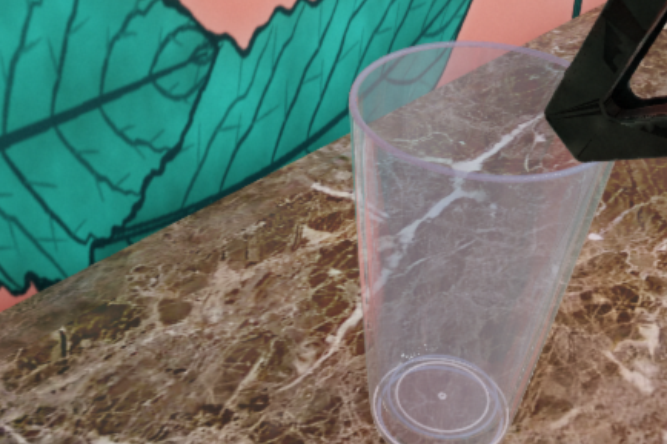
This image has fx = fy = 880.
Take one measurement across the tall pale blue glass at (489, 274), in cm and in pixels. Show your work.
True size ≈ 14.5 cm
Edges: (475, 41), (500, 443)
Size in pixels = √((500 - 475)² + (443 - 41)²) = 403 px
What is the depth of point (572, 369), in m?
0.377
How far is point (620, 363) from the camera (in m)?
0.381
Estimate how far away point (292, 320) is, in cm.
39.6
